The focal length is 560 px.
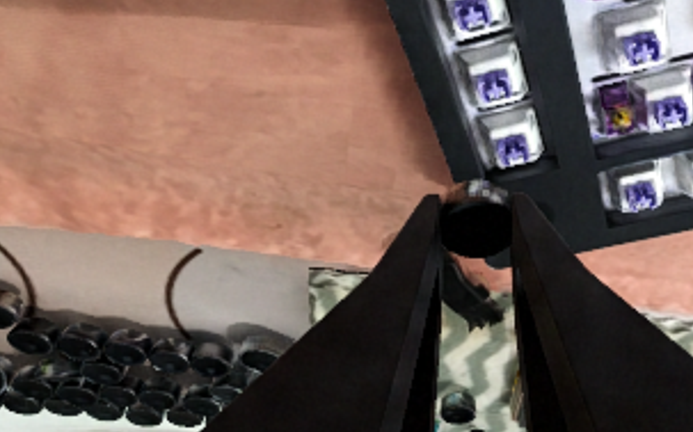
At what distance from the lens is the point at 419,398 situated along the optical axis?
99 mm

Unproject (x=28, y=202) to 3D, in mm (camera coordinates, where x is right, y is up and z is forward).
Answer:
(-102, 7, 216)

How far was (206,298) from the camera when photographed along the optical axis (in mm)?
246

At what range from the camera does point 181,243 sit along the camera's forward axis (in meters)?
0.225

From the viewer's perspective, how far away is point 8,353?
28.9 cm

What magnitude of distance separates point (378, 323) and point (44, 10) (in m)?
0.140

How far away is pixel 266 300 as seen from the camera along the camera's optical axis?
24.3 cm

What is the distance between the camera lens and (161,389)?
279 mm

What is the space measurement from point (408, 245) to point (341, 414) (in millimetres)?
36

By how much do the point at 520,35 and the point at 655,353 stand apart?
8.6cm

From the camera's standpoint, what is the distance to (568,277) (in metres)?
0.074

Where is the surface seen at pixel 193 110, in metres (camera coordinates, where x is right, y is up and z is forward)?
(-0.044, 0.033, 0.178)

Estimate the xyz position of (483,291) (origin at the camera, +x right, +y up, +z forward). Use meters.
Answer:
(0.052, -0.028, 0.208)

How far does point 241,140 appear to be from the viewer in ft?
0.600

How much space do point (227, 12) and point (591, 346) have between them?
0.129m

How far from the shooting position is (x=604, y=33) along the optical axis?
4.53 inches
